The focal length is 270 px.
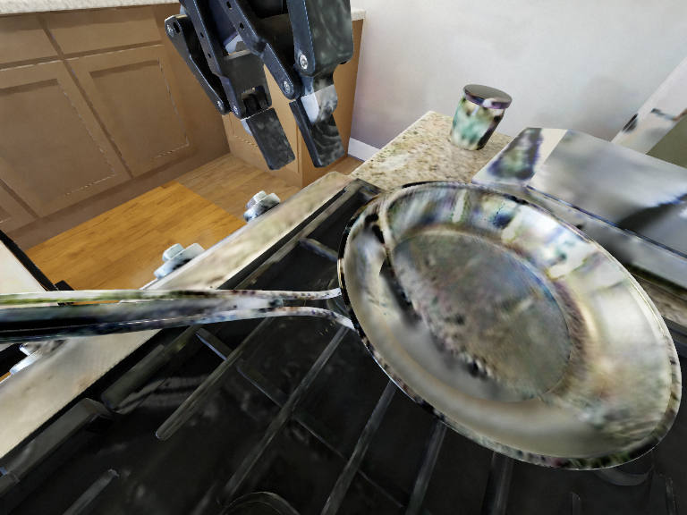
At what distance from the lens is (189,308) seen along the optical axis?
0.491 ft

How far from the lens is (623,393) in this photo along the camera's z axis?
0.655ft

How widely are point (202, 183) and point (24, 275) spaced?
163.6 cm

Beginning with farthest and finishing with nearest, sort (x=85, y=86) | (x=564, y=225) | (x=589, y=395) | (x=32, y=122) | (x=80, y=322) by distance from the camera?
(x=85, y=86) > (x=32, y=122) > (x=564, y=225) > (x=589, y=395) > (x=80, y=322)

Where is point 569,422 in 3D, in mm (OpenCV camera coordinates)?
(162, 118, 193)

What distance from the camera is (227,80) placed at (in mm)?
163

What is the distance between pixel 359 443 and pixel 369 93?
2078 mm

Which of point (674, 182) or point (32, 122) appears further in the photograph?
point (32, 122)

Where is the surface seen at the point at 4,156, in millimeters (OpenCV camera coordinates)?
(-1462, -435, 1163)

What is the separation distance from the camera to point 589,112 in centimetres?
130.8

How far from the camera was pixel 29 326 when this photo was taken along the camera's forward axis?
0.390 ft

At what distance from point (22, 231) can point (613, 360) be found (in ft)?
6.997

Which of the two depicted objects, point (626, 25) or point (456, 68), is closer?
point (626, 25)

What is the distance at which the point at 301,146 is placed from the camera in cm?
167.5

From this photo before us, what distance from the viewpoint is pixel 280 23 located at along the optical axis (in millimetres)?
129

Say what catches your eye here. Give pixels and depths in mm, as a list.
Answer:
- grate (149, 377): 210 mm
- small cylindrical container (485, 104): 480 mm
- silver frying pan (557, 349): 240 mm
- stove knob (170, 257): 288 mm

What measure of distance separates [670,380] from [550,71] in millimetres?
1669

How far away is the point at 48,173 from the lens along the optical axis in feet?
4.278
